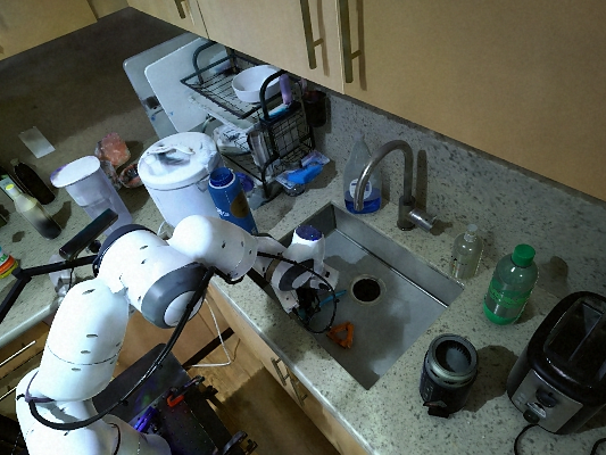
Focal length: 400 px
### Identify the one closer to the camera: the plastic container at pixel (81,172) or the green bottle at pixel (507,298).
green bottle

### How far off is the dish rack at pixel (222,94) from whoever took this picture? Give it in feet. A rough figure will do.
5

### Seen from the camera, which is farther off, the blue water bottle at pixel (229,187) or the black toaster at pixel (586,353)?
blue water bottle

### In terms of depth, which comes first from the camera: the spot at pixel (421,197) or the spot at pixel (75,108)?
spot at pixel (421,197)

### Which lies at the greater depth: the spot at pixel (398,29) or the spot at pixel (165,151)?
spot at pixel (165,151)

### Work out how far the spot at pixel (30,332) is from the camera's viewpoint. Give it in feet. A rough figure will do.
4

